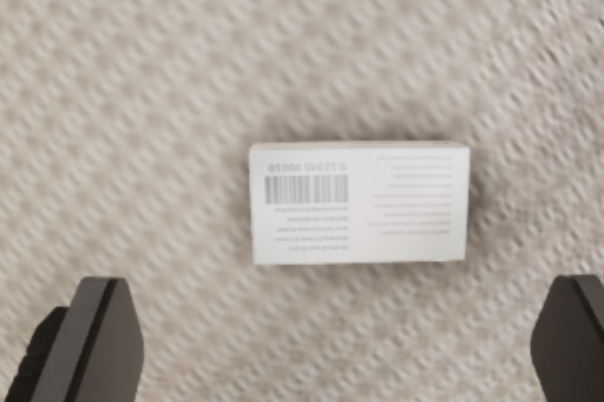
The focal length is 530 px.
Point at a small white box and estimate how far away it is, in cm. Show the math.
Location: (378, 188)
Edge pixels: (251, 204), (468, 199)
Span in pixels = √((468 - 251)² + (204 - 199)²) = 217 px
True span ≈ 5.5 cm
Distance = focal length · true span / span in pixels = 530 · 5.5 / 217 = 13.4 cm
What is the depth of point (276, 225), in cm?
13.3
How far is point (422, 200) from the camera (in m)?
0.131
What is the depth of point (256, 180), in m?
0.130
